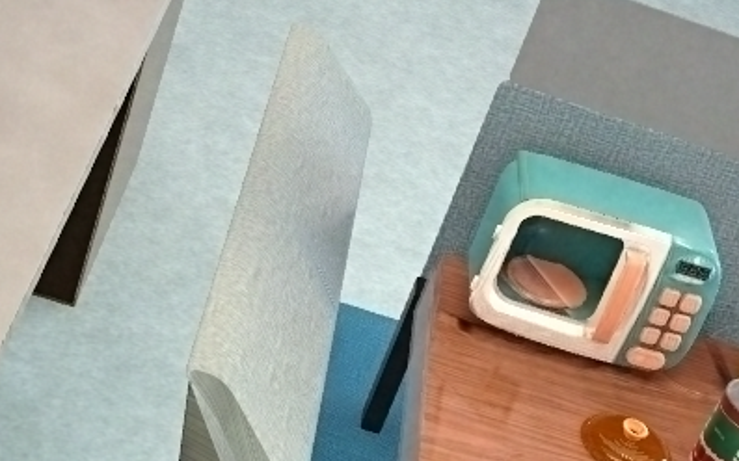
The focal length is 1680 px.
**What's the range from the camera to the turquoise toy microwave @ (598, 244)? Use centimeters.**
152 cm

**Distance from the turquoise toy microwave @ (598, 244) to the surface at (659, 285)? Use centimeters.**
7 cm

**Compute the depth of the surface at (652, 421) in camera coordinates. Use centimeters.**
154 cm

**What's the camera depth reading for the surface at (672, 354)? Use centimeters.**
157 cm

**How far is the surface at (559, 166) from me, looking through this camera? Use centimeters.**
156 cm

